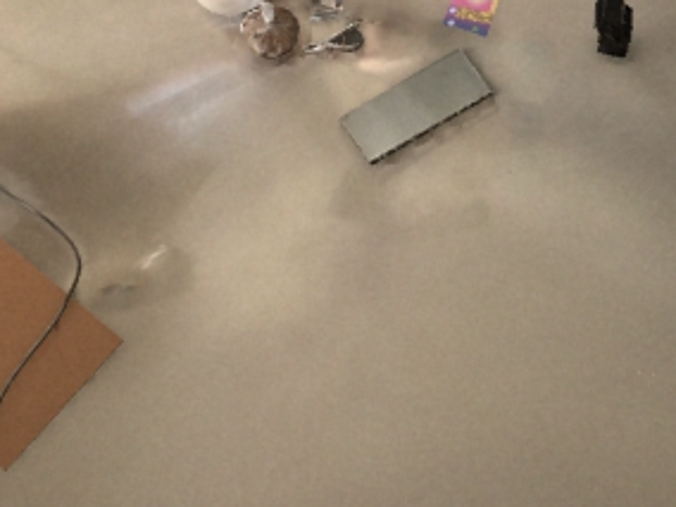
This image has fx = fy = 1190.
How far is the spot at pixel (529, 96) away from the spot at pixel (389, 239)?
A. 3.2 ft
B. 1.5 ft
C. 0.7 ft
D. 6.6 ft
B
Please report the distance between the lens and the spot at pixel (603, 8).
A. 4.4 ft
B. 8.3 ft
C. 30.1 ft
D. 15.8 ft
B
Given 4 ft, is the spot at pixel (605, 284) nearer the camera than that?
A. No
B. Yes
A
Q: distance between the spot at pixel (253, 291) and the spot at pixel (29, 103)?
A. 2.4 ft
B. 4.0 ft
A
